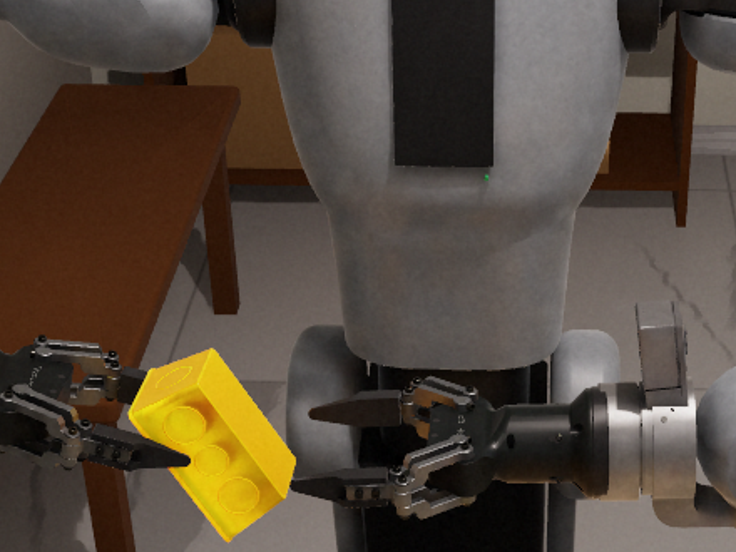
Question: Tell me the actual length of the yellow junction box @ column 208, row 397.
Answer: 11.4 cm

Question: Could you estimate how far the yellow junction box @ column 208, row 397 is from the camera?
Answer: 103.7 cm

